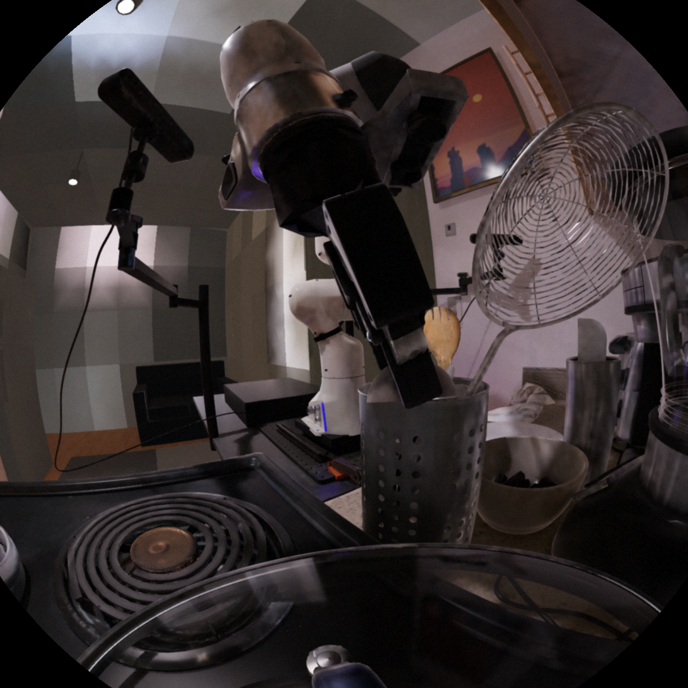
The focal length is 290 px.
| estimated depth of the white spatula at (590, 347) | 287 mm |
| lens-to-pixel (296, 408) distance | 1005 mm |
| distance from camera to the wire mesh strainer at (573, 115) | 55 mm |
| depth order pixel (391, 453) vs pixel (281, 562) - farther | Pixel (391, 453) |
| pixel (390, 489) depth estimate | 206 mm |
| closest to lens, pixel (612, 430) or pixel (274, 161) | Pixel (274, 161) |
| sensor-to-pixel (226, 174) distance | 187 mm |
| Euclidean pixel (391, 453)–the white spatula at (590, 347) | 320 mm |
